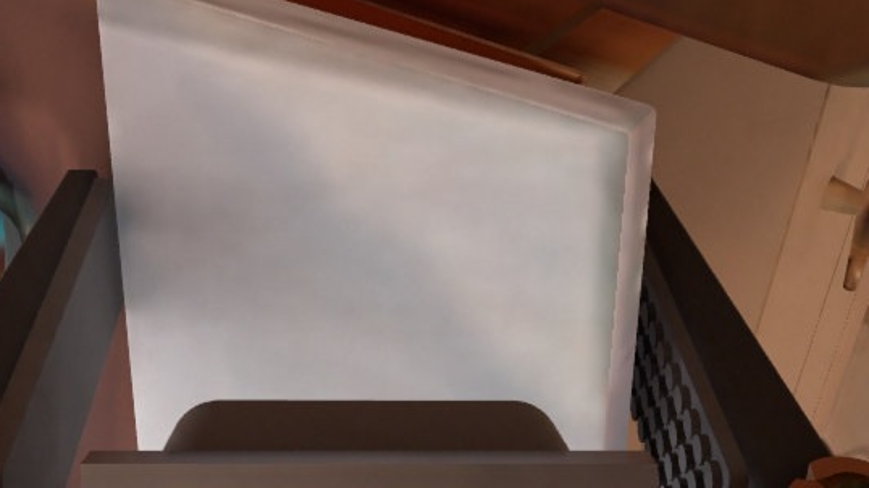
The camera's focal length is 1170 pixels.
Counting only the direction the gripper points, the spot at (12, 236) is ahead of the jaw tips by 7 mm.
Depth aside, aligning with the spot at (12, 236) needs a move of 58 mm to the left and 11 mm down.
